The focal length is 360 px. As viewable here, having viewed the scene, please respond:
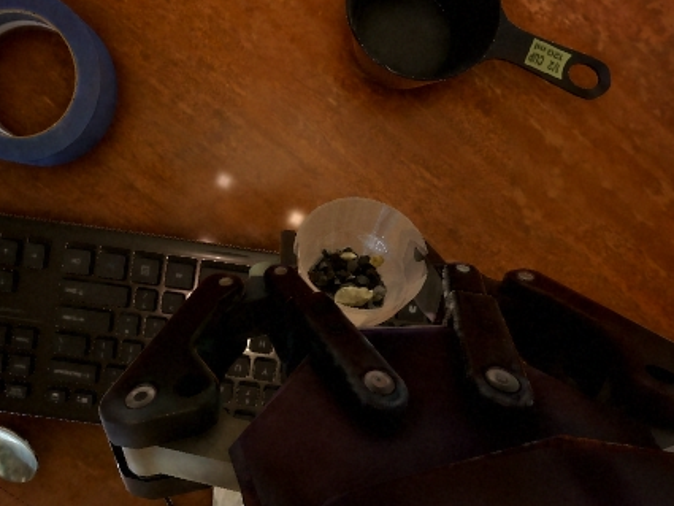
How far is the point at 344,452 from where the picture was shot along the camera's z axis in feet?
0.216

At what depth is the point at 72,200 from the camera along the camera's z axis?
0.772 feet

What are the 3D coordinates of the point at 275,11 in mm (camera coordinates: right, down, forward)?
(-45, -167, 244)

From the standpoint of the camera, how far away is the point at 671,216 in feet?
1.000

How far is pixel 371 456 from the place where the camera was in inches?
2.60

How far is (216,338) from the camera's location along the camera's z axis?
11.9cm

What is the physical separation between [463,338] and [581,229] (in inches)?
10.03

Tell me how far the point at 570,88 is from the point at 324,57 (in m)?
0.155

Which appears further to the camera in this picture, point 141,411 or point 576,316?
point 576,316

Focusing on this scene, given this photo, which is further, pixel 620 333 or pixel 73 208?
pixel 73 208

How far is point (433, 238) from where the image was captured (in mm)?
279

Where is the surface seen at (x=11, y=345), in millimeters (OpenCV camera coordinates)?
(-226, 64, 218)

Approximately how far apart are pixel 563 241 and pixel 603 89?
104 millimetres

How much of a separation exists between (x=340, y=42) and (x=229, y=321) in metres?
0.224

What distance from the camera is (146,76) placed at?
9.25 inches

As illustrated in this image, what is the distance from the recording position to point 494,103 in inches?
10.83

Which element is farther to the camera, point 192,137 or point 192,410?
point 192,137
